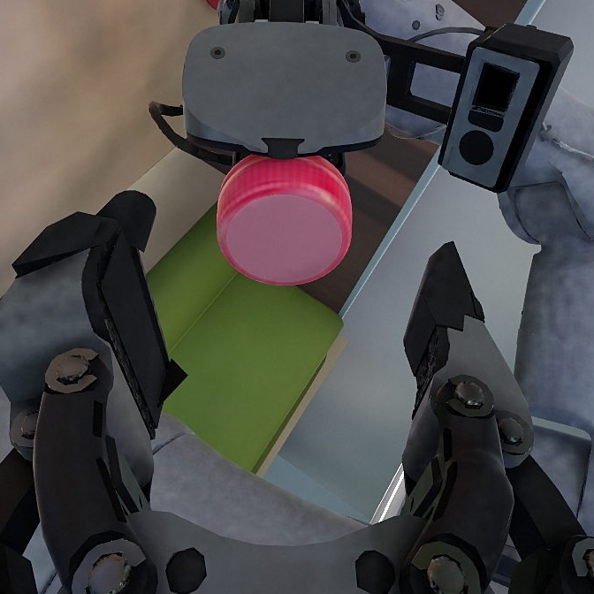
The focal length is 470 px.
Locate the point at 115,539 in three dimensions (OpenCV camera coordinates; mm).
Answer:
(-24, 32, 62)

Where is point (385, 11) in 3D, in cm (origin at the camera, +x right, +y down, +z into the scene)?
(5.4, -17.2, 28.4)

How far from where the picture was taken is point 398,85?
25.2cm

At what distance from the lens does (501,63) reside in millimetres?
197

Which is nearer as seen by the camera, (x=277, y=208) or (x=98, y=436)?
(x=98, y=436)

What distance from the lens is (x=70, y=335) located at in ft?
0.274

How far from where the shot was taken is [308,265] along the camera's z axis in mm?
145

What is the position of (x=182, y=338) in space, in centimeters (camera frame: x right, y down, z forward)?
(-48.1, 17.6, 197.3)

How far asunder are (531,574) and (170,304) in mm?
1588

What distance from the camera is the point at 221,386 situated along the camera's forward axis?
1931 millimetres

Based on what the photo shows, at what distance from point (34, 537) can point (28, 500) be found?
30.8 cm

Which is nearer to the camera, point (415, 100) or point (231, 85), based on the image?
point (231, 85)

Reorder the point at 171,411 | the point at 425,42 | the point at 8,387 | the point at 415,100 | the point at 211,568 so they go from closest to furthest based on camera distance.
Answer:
the point at 211,568
the point at 8,387
the point at 415,100
the point at 425,42
the point at 171,411

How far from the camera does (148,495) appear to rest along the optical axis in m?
0.107

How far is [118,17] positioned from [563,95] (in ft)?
1.100

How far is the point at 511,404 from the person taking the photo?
0.095 metres

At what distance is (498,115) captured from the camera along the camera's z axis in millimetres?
211

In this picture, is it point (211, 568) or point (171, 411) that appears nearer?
point (211, 568)

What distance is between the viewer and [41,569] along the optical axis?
32.4cm

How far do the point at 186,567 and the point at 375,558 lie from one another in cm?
2.6

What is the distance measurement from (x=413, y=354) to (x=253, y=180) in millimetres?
62

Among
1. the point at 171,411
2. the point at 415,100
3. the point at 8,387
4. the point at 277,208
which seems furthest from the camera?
the point at 171,411

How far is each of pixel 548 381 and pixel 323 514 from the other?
23.3cm
